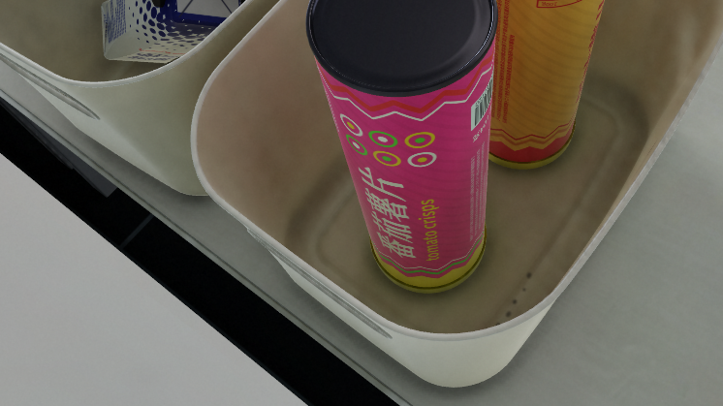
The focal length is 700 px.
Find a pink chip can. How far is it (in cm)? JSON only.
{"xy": [417, 139], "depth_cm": 25.2}
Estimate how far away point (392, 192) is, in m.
0.292
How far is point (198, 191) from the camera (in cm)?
43.1
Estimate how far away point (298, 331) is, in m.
1.146
